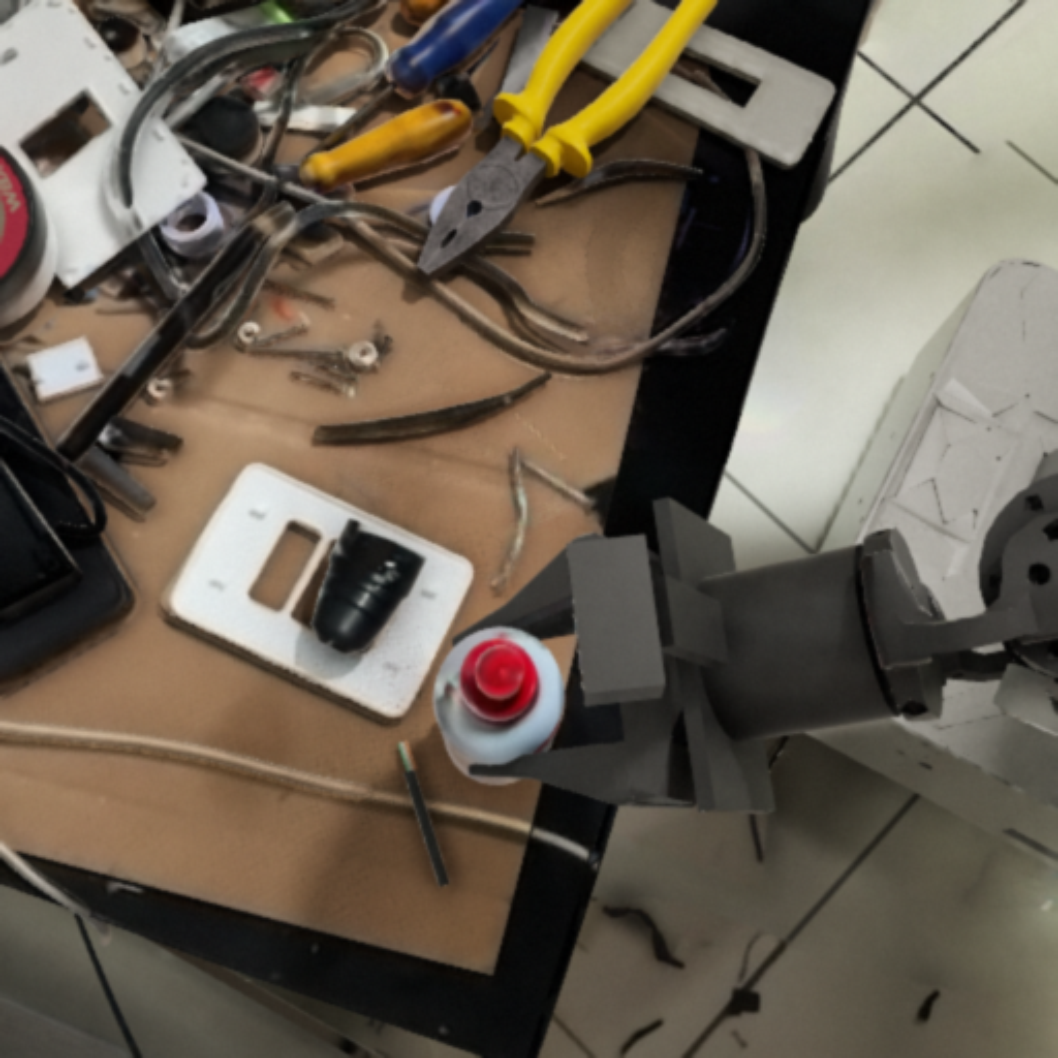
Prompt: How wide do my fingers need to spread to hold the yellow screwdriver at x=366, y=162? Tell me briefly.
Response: 2.2 cm wide.

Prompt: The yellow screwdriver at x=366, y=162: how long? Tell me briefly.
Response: Around 9.2 cm long.

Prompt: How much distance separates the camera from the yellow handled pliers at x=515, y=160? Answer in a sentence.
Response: I'd say 60.7 cm.

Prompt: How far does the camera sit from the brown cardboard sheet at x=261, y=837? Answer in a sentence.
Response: The camera is 52.7 cm from the brown cardboard sheet at x=261, y=837.

